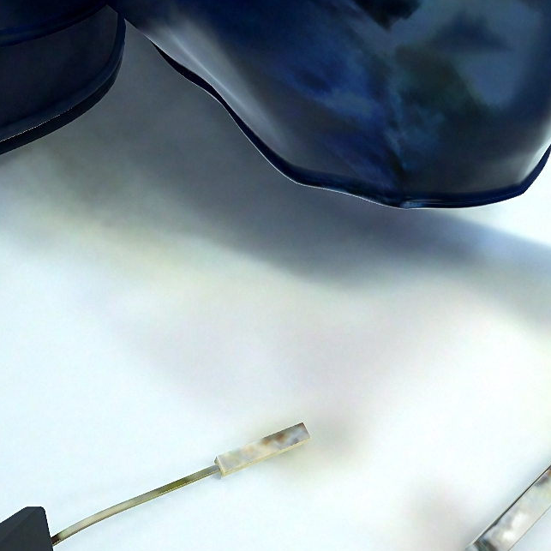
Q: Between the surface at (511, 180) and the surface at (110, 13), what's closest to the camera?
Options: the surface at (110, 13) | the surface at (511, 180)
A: the surface at (511, 180)
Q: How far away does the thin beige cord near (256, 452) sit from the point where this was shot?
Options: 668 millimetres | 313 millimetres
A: 313 millimetres
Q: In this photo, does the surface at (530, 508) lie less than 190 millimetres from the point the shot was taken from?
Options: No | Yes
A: No
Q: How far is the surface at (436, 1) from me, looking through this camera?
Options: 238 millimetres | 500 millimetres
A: 238 millimetres
